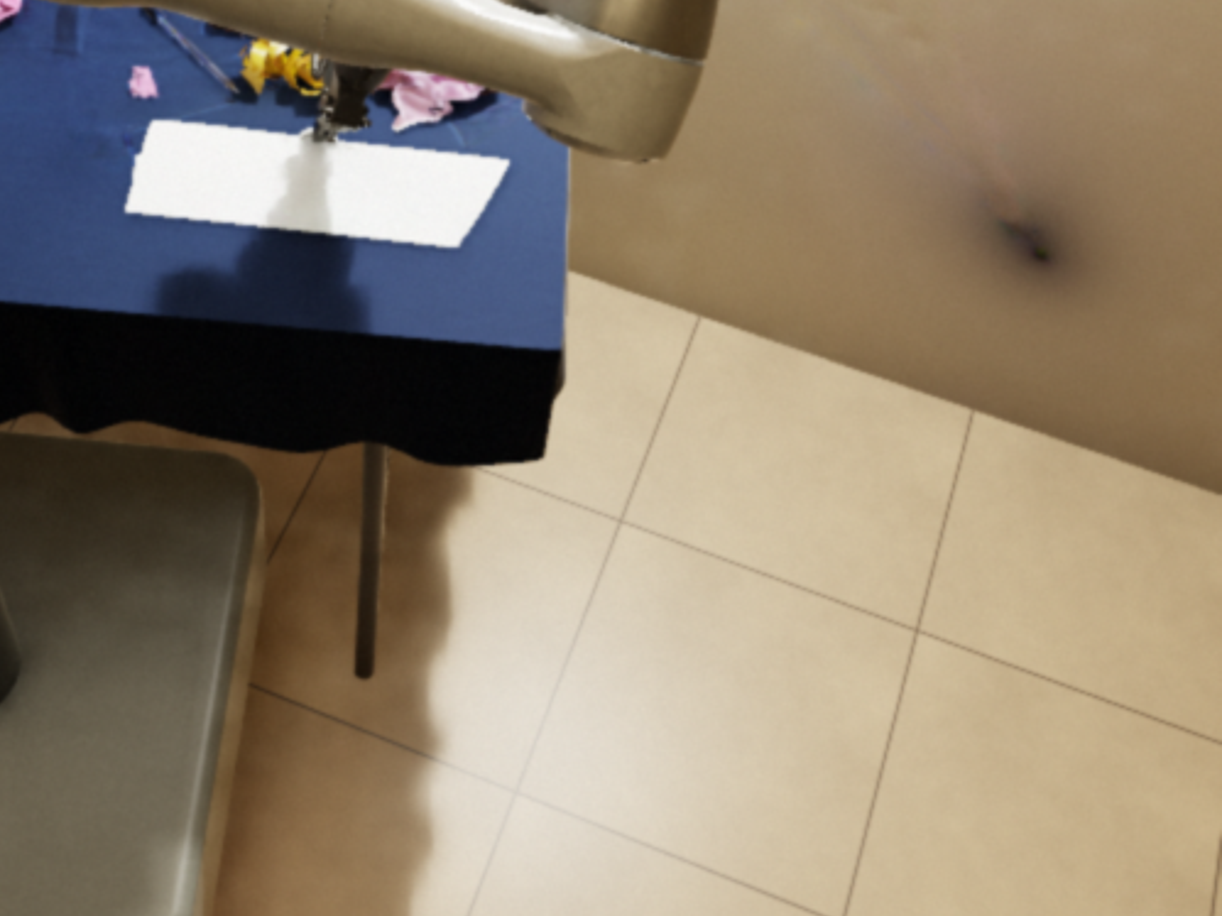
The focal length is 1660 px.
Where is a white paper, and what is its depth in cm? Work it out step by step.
Pixel: (439, 211)
Edges: (134, 160), (489, 199)
Apparent span = sqrt((489 - 134)^2 + (199 - 160)^2) = 357 px
Actual span ≈ 32.0 cm
Distance = focal length * actual span / apparent span = 1660 * 32.0 / 357 = 148.8 cm
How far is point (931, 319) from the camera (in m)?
2.22
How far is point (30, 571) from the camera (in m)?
1.81
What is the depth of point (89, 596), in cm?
179.5
